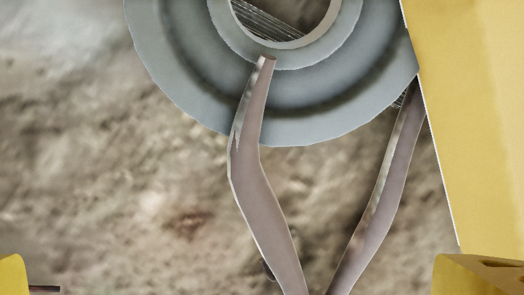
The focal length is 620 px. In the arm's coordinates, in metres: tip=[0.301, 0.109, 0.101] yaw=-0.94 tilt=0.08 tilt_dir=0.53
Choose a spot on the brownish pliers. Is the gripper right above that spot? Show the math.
Brownish pliers: pixel (254, 178)
Where the gripper would land: (245, 95)
Offset right in the picture ≈ 0.003 m
Offset up in the picture ≈ -0.035 m
Picture right, in the arm's axes = (cos(yaw), sin(yaw)) = (cos(-0.94), sin(-0.94)) = (0.590, -0.808)
Picture up, in the arm's axes = (-sin(yaw), cos(yaw)) = (0.808, 0.590)
Move = offset right × picture right + offset up × picture up = 0.003 × (0.590, -0.808) + (-0.035) × (0.808, 0.590) = (-0.027, -0.023) m
New position = tip + move = (0.301, 0.109) + (-0.027, -0.023) = (0.274, 0.086) m
Length of the move = √((-0.027)² + (-0.023)²) = 0.035 m
Lined up (within 0.02 m)? 0.035 ≥ 0.02, so no
